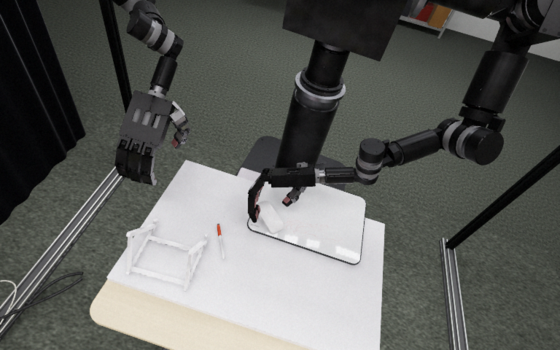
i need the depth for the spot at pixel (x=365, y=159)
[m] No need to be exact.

0.9 m

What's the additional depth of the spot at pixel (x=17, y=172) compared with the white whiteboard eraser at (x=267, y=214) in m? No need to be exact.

0.6 m

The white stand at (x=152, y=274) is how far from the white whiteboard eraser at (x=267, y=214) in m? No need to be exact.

0.4 m

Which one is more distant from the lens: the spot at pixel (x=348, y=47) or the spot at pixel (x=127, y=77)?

the spot at pixel (x=127, y=77)

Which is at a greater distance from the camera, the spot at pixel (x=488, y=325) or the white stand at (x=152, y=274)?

the spot at pixel (x=488, y=325)

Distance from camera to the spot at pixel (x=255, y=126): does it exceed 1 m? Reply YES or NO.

YES

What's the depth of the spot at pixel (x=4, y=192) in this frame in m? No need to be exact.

1.6 m

